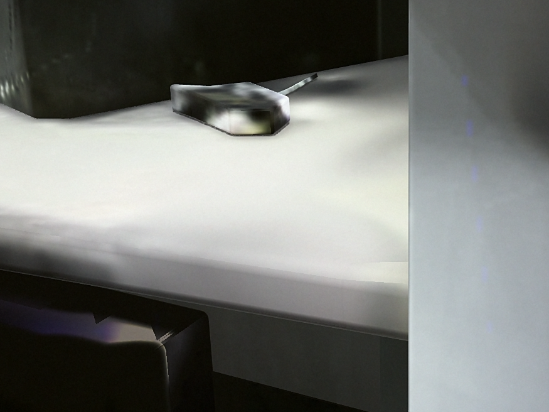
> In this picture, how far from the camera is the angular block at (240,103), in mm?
556
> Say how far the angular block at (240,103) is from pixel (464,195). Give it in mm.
410
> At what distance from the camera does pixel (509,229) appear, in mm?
151
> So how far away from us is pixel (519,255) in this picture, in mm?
151
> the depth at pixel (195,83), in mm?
653
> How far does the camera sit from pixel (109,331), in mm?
1399
